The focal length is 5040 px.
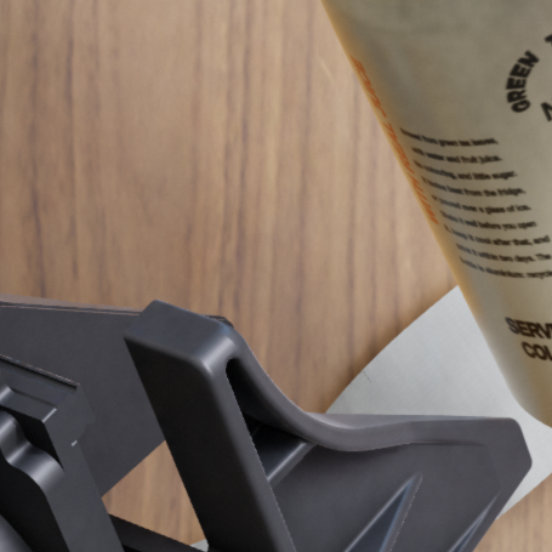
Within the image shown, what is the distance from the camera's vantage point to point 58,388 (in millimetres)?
870

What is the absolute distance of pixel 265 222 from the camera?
46.89 inches

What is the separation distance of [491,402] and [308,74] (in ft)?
0.295

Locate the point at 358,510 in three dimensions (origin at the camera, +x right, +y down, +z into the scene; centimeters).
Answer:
(1.5, 4.3, 92.1)

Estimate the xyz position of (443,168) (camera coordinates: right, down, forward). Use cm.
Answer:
(3.3, -2.2, 100.7)

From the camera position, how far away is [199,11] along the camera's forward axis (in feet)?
3.880

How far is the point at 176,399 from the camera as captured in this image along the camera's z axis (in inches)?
34.11

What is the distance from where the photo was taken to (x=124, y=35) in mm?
1172

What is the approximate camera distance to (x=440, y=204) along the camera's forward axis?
1.019 metres

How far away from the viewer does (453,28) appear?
0.975m

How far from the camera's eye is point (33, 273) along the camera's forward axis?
115.7cm

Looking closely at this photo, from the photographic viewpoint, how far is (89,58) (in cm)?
116.6

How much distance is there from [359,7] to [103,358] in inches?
3.33

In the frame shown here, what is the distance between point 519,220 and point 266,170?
0.621 ft

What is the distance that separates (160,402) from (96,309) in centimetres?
11.0

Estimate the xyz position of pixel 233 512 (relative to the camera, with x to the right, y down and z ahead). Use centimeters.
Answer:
(-0.7, 4.1, 88.0)

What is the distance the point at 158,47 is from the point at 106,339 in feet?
0.675

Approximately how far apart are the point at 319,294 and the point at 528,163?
0.206 meters
